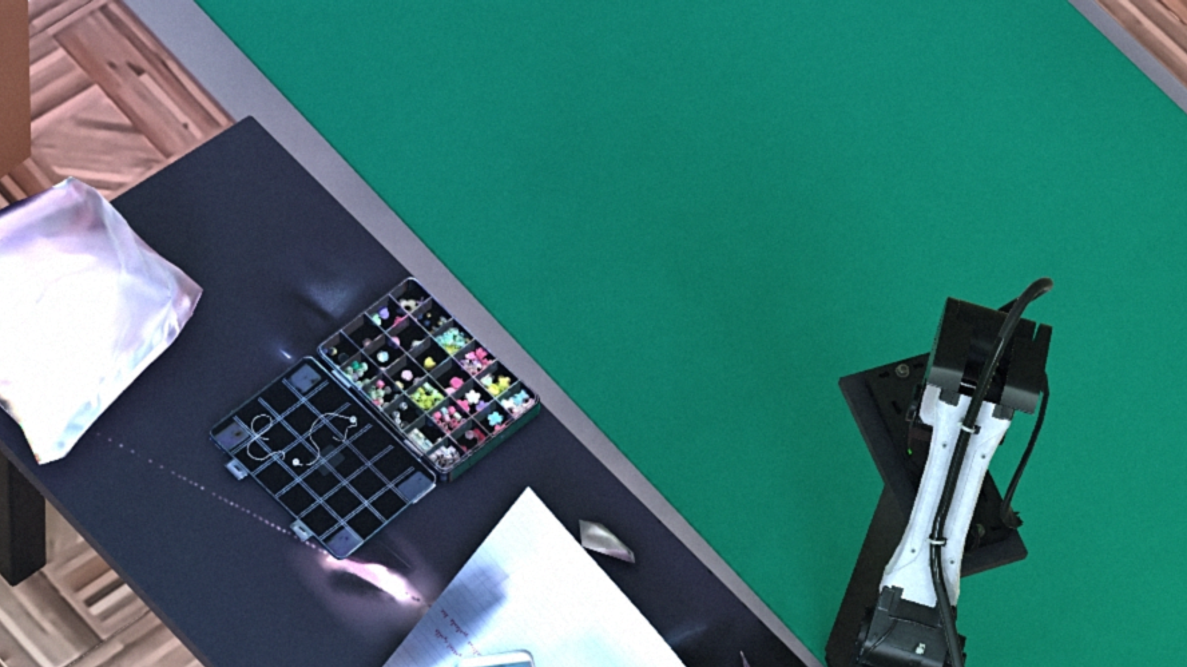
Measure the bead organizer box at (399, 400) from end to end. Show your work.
Physical span ≈ 25.2 cm
Edges: (272, 499), (479, 340)
Span in the image = √((479 - 272)² + (499 - 340)²) = 261 px
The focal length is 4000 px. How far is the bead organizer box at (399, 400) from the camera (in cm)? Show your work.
Depth = focal length · physical span / span in the image = 4000 · 25.2 / 261 = 386.2 cm
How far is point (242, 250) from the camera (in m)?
3.734
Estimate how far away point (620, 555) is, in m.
3.605
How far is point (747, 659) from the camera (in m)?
3.579
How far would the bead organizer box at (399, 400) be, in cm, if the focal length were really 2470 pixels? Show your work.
Depth = focal length · physical span / span in the image = 2470 · 25.2 / 261 = 238.5 cm
